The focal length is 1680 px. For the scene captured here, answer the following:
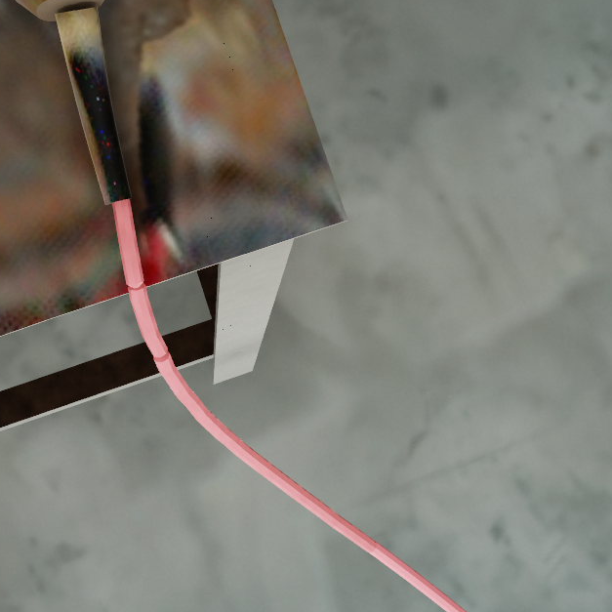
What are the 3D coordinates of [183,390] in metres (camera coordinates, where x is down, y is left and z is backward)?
(0.036, 0.052, -0.718)

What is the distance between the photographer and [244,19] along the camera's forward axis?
2.293 feet

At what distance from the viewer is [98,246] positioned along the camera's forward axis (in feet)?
2.241

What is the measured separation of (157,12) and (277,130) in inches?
2.75

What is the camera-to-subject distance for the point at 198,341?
120.2cm

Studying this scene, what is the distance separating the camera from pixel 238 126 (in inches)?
27.28

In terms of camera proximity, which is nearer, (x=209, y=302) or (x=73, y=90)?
(x=73, y=90)

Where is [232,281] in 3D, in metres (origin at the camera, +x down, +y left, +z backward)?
(-0.012, 0.036, -0.832)

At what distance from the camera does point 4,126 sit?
0.687 metres

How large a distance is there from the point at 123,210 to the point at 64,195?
0.095ft

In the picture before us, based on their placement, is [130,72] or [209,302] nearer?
[130,72]

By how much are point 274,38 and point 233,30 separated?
0.68 inches

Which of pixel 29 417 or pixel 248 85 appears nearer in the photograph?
pixel 248 85

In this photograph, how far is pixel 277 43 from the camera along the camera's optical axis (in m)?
0.698

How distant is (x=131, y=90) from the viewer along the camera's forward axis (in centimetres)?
69.2

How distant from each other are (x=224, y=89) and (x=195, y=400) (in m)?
0.135

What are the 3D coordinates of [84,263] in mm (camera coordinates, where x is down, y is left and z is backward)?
(-17, 90, -682)

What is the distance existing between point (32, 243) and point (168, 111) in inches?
3.05

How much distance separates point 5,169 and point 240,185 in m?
0.096

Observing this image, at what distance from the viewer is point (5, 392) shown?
118.9 centimetres

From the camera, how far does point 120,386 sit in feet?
3.920
